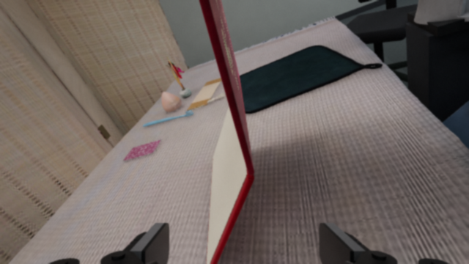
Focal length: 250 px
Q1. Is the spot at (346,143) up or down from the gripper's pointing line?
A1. In the gripper's frame, the vertical direction toward the spot at (346,143) is up.

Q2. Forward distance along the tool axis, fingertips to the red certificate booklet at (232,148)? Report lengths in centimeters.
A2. 13.5 cm in the pointing direction.

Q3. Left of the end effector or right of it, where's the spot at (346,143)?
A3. Right for the spot at (346,143).

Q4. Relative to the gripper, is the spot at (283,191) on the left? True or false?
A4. False

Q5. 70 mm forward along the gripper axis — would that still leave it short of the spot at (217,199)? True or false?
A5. True

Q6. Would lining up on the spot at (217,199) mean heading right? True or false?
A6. False

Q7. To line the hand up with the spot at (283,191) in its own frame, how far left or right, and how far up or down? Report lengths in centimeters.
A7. It's 6.3 cm right and 1.8 cm down in the gripper's frame.

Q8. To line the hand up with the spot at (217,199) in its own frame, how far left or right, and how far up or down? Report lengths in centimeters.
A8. The alignment correction needed for the spot at (217,199) in the gripper's own frame is 2.7 cm left and 1.9 cm down.

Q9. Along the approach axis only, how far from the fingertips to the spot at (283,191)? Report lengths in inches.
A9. 7.8 in forward.

